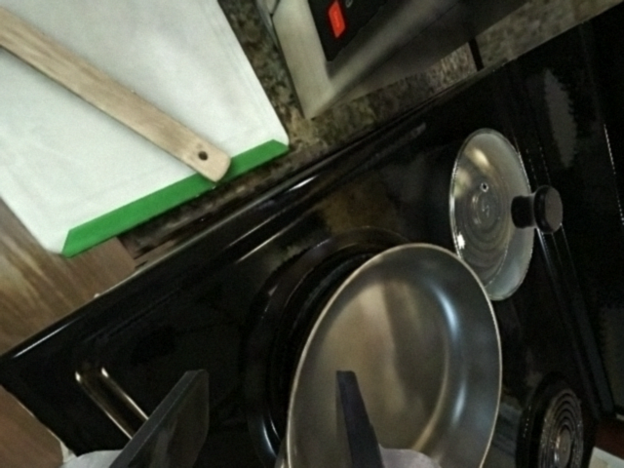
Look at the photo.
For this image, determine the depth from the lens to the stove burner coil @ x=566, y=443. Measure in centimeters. That's 42.5cm.
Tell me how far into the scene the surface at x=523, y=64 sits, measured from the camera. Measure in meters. 0.361m, roughly.
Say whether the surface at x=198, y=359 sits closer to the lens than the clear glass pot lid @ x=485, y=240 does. Yes.
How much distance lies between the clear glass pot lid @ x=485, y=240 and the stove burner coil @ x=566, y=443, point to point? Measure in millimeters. I'd say 452mm.
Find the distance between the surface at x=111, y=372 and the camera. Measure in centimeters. The surface at x=111, y=372 sits about 14.0cm away.
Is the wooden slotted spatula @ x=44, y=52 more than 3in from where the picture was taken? Yes.
